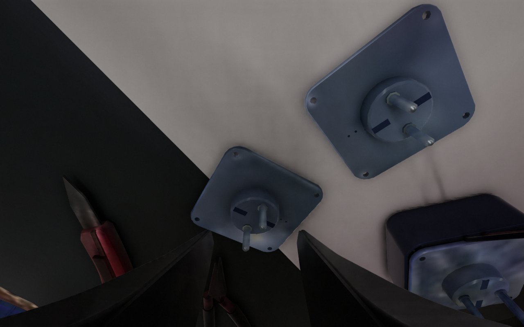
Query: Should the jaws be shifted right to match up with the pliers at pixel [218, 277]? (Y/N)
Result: N
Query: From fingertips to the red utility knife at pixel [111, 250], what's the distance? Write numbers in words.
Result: ten centimetres
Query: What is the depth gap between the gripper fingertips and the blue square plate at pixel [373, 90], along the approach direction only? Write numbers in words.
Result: four centimetres
